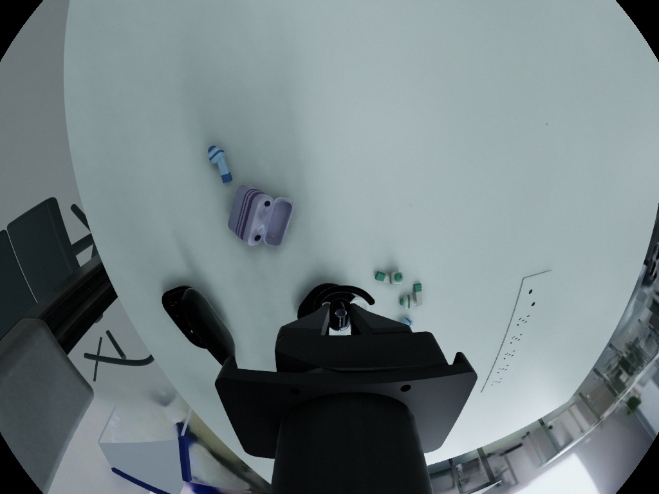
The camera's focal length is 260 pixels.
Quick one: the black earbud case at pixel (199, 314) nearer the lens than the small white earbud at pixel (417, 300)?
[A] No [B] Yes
B
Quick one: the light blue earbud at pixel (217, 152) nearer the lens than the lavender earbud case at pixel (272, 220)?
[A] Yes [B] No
A
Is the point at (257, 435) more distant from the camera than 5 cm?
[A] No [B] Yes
B
